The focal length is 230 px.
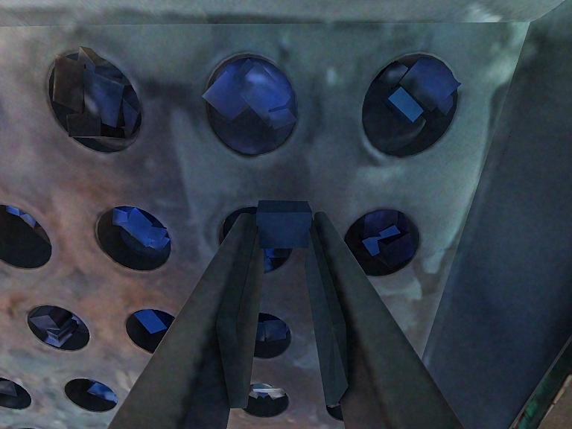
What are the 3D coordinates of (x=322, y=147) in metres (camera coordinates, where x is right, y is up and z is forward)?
(0.014, 0.026, 0.087)

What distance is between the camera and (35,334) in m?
0.130

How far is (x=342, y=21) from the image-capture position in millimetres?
73

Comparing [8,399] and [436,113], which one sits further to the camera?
[8,399]

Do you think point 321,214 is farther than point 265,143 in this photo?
No

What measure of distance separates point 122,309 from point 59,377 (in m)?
0.079

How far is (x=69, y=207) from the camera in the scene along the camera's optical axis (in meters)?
0.099

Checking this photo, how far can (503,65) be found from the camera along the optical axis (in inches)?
3.00

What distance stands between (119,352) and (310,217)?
0.483 ft

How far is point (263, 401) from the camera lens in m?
0.160

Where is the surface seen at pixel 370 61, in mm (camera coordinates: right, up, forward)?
(29, 52, 77)

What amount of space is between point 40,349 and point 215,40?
0.191m

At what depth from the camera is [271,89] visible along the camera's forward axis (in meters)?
0.078

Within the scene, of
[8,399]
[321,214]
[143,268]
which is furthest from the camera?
[8,399]

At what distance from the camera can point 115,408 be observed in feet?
0.499

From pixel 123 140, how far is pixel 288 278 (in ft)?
0.312

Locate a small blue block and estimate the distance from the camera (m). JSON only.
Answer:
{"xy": [295, 217], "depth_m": 0.064}

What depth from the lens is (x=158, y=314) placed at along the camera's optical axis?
0.127m
